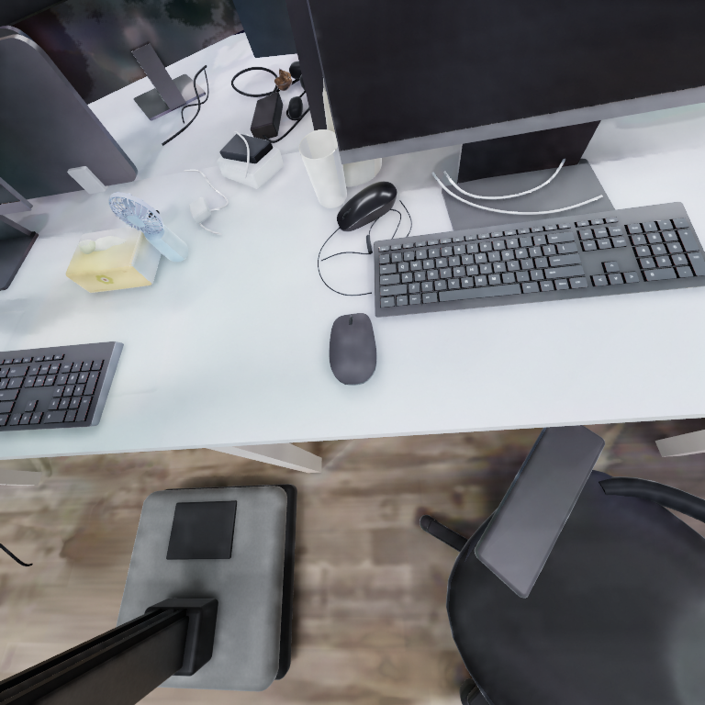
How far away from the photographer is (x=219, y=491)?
97.9 cm

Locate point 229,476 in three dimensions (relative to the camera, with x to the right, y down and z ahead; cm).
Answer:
(-46.1, 46.8, 117.0)

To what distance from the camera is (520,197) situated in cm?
50.2

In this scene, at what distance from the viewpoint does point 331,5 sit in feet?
1.017

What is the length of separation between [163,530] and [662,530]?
120.4 cm

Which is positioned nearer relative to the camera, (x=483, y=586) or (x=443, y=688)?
(x=483, y=586)

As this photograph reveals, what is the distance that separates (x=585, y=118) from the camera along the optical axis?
381 millimetres

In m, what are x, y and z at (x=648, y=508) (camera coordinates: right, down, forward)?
(0.534, 0.281, 0.561)

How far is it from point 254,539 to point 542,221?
102.1cm

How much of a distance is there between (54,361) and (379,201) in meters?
0.593

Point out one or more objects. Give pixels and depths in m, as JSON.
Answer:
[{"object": "small blue fan", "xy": [178, 252], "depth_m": 0.561}, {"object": "yellow tissue box", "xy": [115, 249], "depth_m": 0.538}, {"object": "white cup", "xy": [319, 152], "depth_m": 0.540}, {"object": "grey computer mouse", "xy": [345, 361], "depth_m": 0.403}, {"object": "black computer mouse", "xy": [378, 198], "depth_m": 0.522}, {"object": "white rectangular box", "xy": [274, 161], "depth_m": 0.620}]

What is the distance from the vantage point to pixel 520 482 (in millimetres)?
451

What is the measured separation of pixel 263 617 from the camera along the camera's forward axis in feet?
2.685

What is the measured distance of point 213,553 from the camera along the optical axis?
2.921 feet

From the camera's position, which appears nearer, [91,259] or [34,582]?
[91,259]

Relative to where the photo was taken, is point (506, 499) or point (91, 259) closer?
point (506, 499)

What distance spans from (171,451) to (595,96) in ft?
4.958

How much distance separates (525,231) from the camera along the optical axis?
0.453 meters
